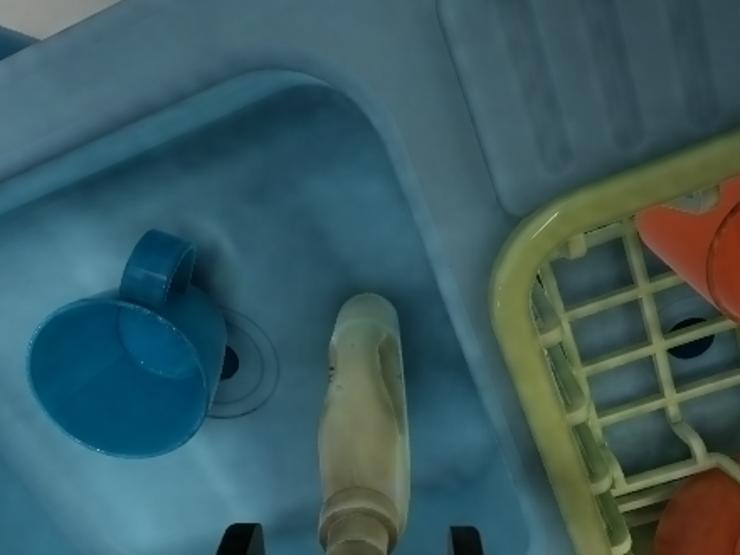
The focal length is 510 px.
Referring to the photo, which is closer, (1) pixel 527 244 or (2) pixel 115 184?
(1) pixel 527 244

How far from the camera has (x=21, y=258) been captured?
19.9 cm

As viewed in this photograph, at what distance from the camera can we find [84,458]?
228 millimetres

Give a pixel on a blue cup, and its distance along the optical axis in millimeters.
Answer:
(147, 342), 206 millimeters

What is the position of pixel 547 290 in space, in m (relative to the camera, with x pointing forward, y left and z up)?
(0.180, -0.063, -0.005)

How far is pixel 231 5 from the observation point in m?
0.110

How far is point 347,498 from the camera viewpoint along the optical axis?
120 mm

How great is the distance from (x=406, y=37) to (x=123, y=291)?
0.364 feet

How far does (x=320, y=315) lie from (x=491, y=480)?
0.308ft

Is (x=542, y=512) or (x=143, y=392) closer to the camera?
(x=542, y=512)

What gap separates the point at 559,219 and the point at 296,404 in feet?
0.460

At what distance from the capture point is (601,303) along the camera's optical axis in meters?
0.180

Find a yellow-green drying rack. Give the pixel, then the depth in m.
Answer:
[540, 243], 0.114 m

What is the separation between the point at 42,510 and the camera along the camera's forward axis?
225 millimetres

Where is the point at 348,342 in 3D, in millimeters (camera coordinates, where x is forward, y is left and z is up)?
(151, 6, -19)

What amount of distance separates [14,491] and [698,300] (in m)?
0.283

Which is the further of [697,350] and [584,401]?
[697,350]

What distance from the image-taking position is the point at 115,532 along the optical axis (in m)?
0.242

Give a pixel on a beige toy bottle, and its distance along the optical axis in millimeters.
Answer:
(355, 533), 113 millimeters

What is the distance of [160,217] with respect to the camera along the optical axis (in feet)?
0.625
